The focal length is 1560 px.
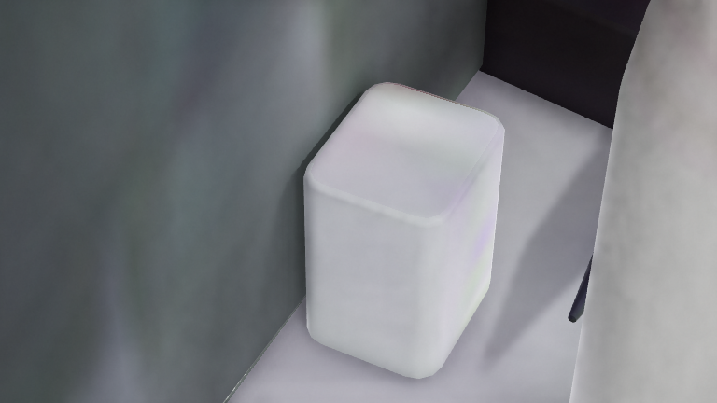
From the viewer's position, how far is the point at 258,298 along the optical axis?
1.079 ft

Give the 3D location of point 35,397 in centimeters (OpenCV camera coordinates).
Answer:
(-5.3, 3.2, 25.6)

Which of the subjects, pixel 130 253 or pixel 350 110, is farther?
pixel 350 110

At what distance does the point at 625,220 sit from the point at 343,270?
9.6 centimetres

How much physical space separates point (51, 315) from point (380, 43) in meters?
0.12

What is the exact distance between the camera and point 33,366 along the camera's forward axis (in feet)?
0.83

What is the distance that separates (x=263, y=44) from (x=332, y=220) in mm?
46

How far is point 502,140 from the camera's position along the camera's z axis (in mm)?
328

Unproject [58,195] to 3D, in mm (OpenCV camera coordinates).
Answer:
(-47, -1, 241)

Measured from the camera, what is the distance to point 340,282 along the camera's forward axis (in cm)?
33.0

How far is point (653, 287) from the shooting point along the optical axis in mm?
242

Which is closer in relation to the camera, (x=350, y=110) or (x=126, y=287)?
(x=126, y=287)

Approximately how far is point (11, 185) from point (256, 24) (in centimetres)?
7.1

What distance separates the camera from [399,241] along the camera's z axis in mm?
313

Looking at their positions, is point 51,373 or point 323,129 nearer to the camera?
point 51,373

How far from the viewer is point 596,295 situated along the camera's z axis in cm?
26.4

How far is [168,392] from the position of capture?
0.996 ft
